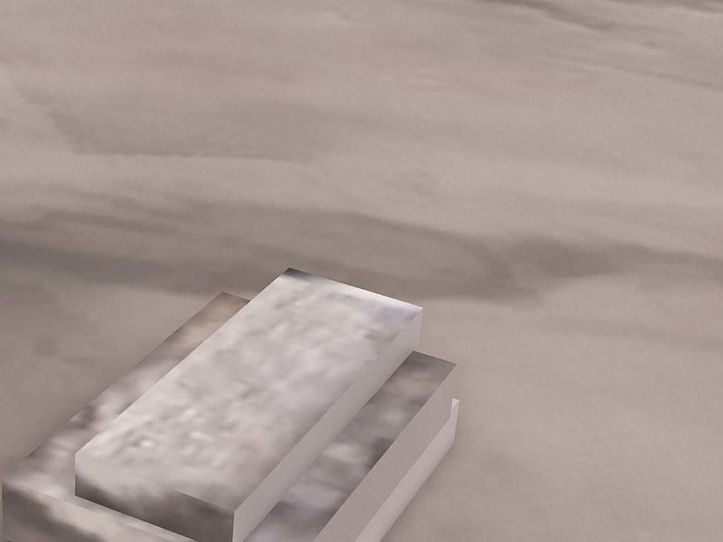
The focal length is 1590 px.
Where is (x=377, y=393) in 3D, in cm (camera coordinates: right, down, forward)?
(0.3, 2.2, 28.7)

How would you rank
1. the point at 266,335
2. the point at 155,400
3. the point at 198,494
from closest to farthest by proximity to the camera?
the point at 198,494 < the point at 155,400 < the point at 266,335

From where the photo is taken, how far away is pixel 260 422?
0.261m

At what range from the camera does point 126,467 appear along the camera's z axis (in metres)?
0.246

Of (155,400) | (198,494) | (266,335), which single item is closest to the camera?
(198,494)

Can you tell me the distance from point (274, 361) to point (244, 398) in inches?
0.53

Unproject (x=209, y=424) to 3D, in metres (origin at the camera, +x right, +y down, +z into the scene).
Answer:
(-0.025, 0.025, 0.259)

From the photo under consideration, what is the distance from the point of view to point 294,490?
0.849 feet

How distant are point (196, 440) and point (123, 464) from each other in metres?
0.013

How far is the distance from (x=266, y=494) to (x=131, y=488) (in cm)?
2.1

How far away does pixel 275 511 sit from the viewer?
254mm

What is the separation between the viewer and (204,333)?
0.300 meters

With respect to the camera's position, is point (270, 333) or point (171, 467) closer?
point (171, 467)

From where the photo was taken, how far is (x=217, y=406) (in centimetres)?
26.4

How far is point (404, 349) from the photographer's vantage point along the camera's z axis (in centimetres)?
29.5

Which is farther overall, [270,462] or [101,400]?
[101,400]

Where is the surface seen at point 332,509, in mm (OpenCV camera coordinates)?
(-5, 38, 255)

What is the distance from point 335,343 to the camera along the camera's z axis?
11.22 inches

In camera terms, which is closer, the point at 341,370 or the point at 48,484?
the point at 48,484

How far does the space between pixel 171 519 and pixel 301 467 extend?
2.6 cm

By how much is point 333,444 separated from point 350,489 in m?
0.013

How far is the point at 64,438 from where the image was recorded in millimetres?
266
